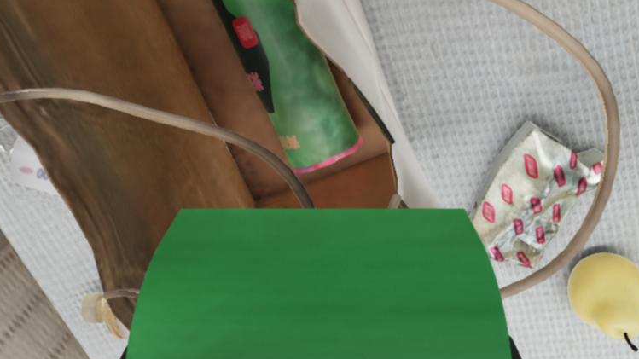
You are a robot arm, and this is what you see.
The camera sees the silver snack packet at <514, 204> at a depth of 47.1 cm.
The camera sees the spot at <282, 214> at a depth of 10.8 cm.
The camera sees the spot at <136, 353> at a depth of 8.3 cm.
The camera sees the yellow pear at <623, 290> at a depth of 47.3 cm.
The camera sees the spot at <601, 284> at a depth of 48.2 cm.
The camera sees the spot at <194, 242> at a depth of 9.8 cm.
